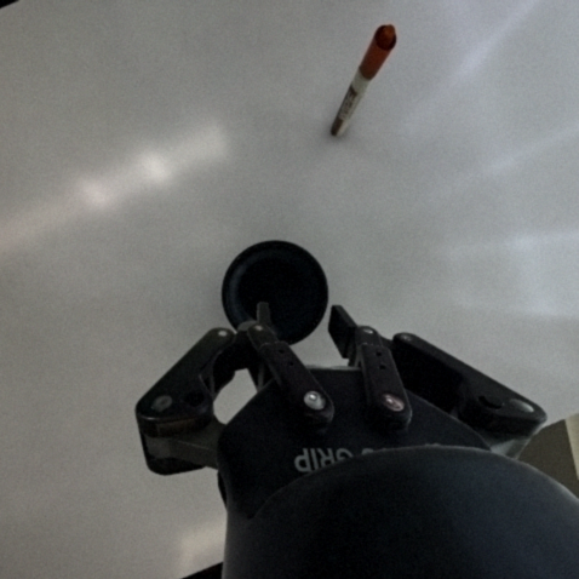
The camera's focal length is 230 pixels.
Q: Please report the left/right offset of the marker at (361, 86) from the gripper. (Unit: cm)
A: Right by 7.1 centimetres.
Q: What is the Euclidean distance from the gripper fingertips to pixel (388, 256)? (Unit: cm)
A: 22.1 centimetres.
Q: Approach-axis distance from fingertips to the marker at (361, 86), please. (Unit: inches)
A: 5.1 inches.
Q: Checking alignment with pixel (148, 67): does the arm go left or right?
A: Left.
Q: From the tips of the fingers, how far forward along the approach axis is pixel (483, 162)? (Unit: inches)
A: 7.8 inches.
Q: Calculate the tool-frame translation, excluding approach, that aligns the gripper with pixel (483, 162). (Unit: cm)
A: Right by 27.4 centimetres, up by 12.6 centimetres.
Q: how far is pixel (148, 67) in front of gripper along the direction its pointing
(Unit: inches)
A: 8.9 inches.
